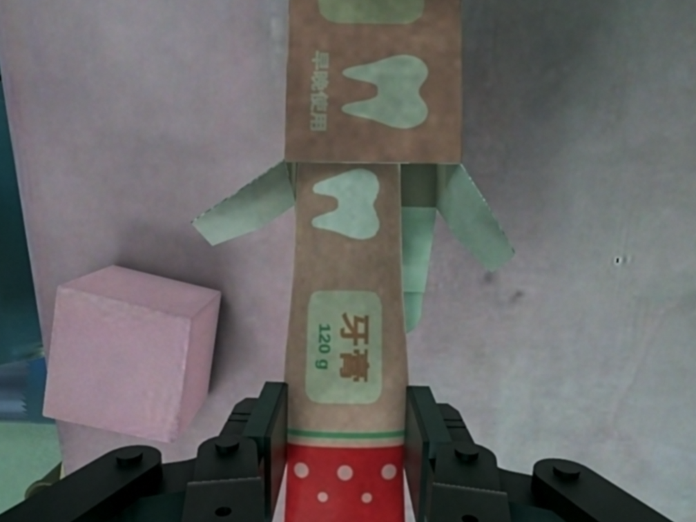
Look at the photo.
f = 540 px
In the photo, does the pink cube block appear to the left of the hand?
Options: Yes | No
Yes
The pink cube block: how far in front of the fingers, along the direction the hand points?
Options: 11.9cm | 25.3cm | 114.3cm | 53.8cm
11.9cm
